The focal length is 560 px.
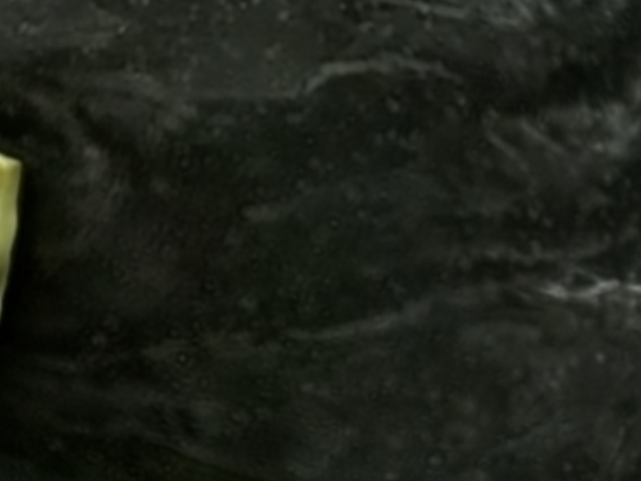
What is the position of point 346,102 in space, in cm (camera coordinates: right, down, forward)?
(0.6, -3.0, 12.0)

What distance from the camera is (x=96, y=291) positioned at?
0.122m

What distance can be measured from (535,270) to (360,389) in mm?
48

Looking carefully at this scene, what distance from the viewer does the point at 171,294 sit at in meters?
0.123

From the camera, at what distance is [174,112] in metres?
0.120

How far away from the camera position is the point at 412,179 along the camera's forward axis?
121mm

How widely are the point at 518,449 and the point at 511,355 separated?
0.081 ft

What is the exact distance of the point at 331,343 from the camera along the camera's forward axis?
12.4 centimetres

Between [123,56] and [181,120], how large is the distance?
21 millimetres

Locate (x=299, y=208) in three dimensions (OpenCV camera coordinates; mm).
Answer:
(-5, -7, 121)

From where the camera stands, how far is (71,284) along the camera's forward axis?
12.2cm

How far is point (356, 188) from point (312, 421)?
0.054 m

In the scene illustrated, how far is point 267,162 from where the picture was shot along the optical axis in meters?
0.121

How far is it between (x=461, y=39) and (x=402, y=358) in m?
0.073

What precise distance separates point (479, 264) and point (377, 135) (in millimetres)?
36

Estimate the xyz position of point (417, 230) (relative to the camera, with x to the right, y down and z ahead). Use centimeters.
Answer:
(2.1, -0.2, 12.2)

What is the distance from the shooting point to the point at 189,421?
0.409 feet

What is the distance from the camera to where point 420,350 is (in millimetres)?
124
